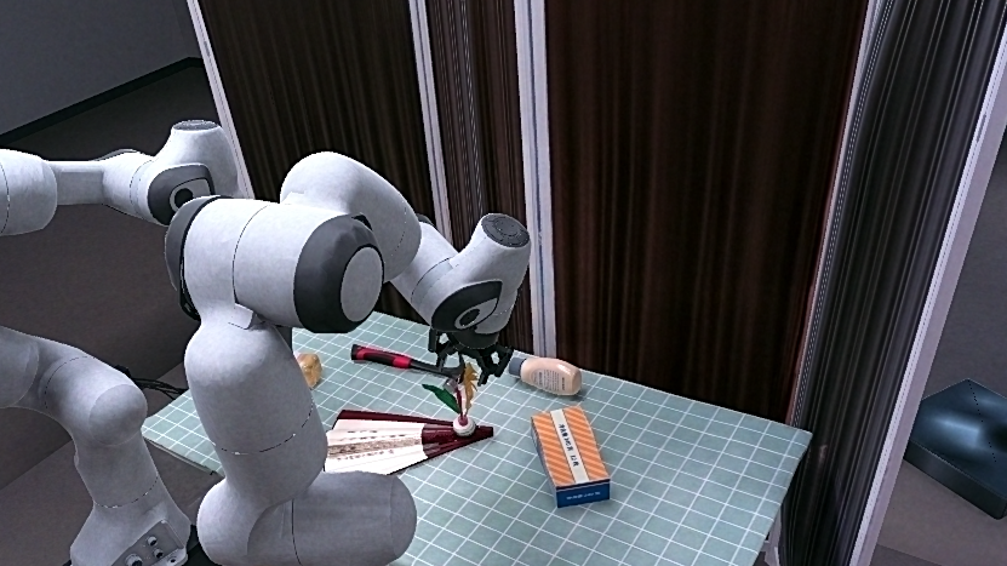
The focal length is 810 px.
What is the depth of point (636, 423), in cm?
150.2
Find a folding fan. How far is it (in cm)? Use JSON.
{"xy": [368, 441], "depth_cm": 152.6}
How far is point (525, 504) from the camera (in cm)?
137.8
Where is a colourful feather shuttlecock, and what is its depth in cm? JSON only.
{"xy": [465, 424], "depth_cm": 150.1}
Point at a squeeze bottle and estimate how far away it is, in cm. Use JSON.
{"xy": [560, 377], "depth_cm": 156.1}
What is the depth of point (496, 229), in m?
1.072
